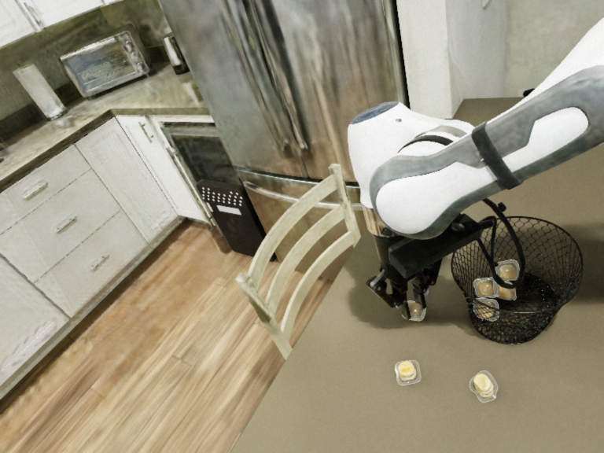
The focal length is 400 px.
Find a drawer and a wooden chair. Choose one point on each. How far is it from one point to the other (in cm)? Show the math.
Drawer: pixel (26, 197), depth ≈ 194.8 cm
Wooden chair: pixel (264, 312), depth ≈ 91.5 cm
Gap across the image ≈ 129.9 cm
Depth gap = 194.8 - 91.5 = 103.3 cm
Total distance = √(gap across the image² + depth gap²) = √(129.9² + 103.3²) = 166.0 cm
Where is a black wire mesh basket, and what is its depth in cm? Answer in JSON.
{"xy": [569, 297], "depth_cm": 55.1}
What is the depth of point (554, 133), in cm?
33.2
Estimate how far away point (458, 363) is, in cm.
62.6
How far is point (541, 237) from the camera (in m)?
0.76
